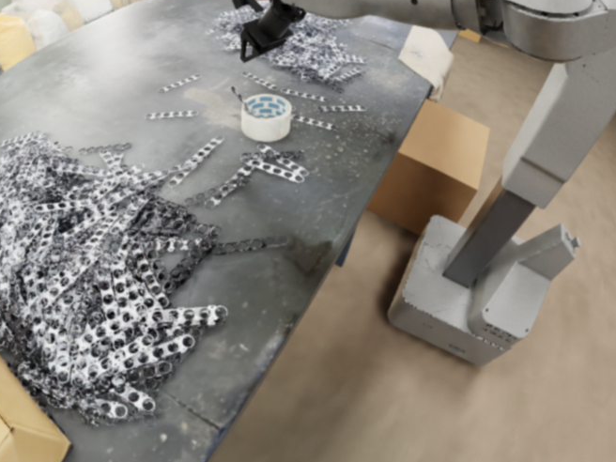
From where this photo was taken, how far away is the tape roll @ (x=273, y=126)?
The estimated depth of the tape roll @ (x=273, y=126) from the camera is 25.0 inches.
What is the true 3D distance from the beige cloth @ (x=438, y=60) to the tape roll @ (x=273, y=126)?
The actual distance between the beige cloth @ (x=438, y=60) and the tape roll @ (x=273, y=126) is close to 28.4 inches.
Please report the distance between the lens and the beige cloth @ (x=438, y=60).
The camera sees the beige cloth @ (x=438, y=60) at a depth of 40.5 inches.
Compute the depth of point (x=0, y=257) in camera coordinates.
The camera depth at point (x=0, y=257) is 16.1 inches.
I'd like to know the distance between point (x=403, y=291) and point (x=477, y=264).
A straight line from point (x=403, y=291) to point (x=477, y=264) would be 11.5 inches long.
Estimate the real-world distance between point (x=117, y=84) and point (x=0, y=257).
Point (x=117, y=84) and point (x=0, y=257) sit about 21.1 inches from each other.
